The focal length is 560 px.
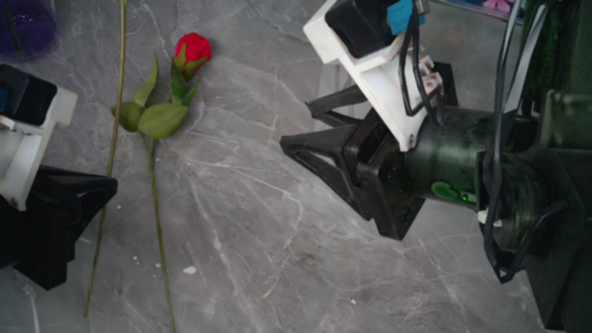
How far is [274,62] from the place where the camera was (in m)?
0.769

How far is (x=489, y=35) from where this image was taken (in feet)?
2.587

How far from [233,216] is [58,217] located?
0.917 feet

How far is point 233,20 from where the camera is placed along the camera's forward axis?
81.6cm

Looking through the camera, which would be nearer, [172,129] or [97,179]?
[97,179]

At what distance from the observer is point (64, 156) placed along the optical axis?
696 millimetres

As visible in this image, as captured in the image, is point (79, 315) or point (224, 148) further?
point (224, 148)

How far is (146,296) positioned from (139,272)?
0.030 m

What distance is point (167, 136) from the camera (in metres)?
0.681

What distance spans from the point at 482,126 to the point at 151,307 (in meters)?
0.415

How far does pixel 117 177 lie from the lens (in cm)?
67.7

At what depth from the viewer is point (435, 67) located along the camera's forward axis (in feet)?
1.184

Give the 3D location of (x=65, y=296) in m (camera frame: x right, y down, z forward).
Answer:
(-0.245, 0.138, 0.598)

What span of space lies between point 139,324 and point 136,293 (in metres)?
0.034

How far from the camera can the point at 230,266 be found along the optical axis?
61.2 centimetres

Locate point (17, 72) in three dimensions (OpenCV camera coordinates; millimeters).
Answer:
(-182, -62, 369)

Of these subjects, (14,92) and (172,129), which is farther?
(172,129)
